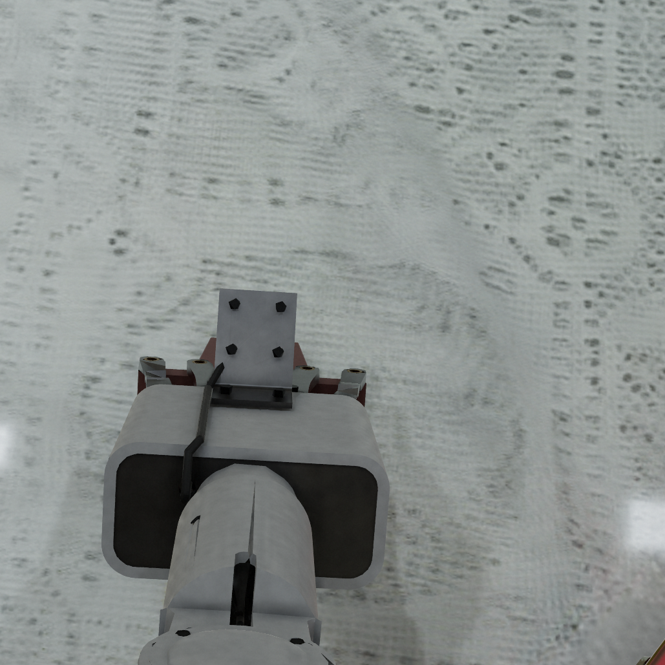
- I'd like the distance from the camera to the spot at pixel (570, 417). Measure in m. Number only.
= 0.708
- Of the spot at pixel (655, 18) and the spot at pixel (545, 543), which has the smaller depth?
= spot at pixel (545, 543)
- Quick one: depth of the spot at pixel (145, 620) in m? Number only.
= 0.659
- How far is the spot at pixel (243, 165) from me, looking through this camera in m? Number only.
= 0.745
- how far is the spot at pixel (243, 165) from the spot at pixel (545, 543) in real life
Measure in m. Number only.
= 0.220
- Along the viewing direction, how far away is the spot at pixel (49, 79) in m? Number only.
= 0.756
- Where along the depth axis is the spot at pixel (289, 582), counting from the camera in m? Number only.
= 0.399
- Estimate the true distance between the spot at pixel (289, 582) and the spot at pixel (655, 18). Measure in m. Number only.
= 0.479
